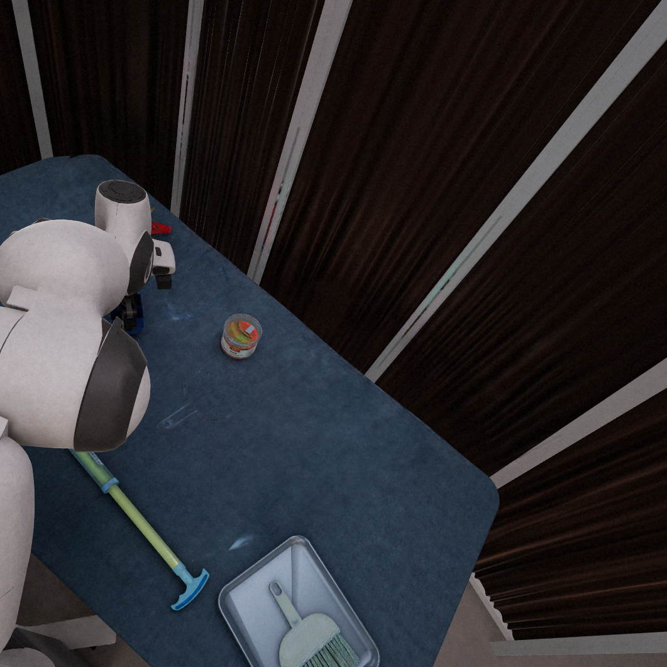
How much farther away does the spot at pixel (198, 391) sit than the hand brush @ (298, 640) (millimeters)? 209mm.
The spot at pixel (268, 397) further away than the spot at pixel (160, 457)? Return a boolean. True
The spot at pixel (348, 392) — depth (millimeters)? 1150mm.
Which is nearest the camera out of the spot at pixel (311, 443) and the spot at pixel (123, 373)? The spot at pixel (123, 373).
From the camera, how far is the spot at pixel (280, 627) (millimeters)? 822mm.
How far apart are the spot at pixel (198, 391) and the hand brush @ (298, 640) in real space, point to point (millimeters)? 517mm.
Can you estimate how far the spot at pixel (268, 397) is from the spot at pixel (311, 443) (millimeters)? 142mm.
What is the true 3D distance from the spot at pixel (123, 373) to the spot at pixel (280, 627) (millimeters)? 661mm.
